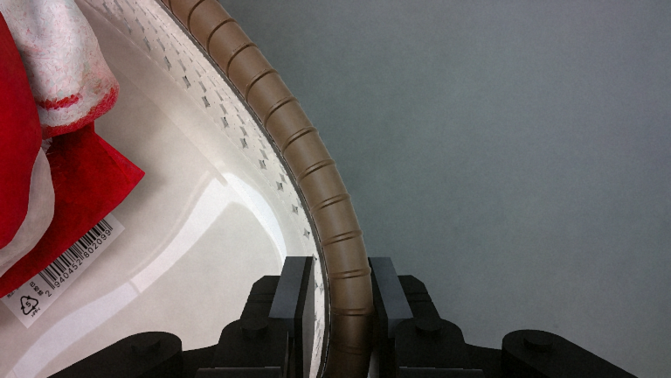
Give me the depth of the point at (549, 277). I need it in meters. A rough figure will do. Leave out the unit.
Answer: 0.38
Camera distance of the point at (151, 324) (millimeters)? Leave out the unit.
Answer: 278
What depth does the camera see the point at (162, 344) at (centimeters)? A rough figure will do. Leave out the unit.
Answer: 11
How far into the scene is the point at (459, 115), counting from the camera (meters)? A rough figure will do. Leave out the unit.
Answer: 0.39
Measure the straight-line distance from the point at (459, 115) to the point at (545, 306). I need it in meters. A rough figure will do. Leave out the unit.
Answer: 0.13
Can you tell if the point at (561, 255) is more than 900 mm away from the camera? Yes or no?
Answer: No.
